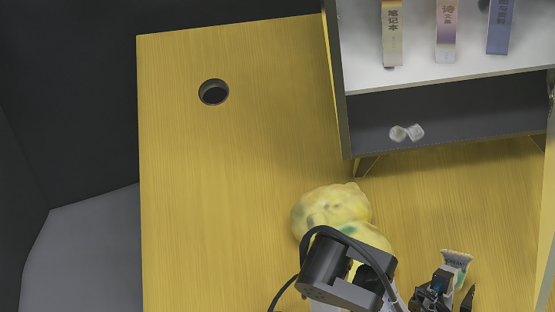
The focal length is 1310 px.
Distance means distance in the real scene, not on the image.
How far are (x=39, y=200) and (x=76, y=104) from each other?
0.368 meters

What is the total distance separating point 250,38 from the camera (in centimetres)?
255.4

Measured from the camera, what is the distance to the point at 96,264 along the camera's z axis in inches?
125.44

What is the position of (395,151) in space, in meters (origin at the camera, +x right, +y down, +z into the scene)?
(0.205, -0.009, 2.279)

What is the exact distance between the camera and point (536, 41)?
211.6 centimetres

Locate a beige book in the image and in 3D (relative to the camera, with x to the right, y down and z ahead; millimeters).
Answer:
[390, 0], at (168, -230, 1944)

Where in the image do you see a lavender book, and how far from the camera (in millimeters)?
(499, 17), 2010 millimeters

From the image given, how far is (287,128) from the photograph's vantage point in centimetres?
246.0

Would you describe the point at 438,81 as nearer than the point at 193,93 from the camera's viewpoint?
Yes

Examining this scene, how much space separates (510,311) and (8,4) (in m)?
1.132

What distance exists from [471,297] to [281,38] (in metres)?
0.662

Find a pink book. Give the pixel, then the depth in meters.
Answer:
(443,5), 1.960 meters

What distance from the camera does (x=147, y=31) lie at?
9.160 feet

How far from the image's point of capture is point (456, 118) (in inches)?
90.08

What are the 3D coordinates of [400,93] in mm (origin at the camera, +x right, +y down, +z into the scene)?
(218, -111, 2320)

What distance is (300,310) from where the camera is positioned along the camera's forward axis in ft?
7.547

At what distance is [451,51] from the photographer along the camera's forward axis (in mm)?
2078

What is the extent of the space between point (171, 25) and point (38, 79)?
1.003 feet

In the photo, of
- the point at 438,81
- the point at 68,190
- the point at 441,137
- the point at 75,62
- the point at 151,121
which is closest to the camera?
the point at 438,81

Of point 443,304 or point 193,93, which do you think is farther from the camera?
point 193,93
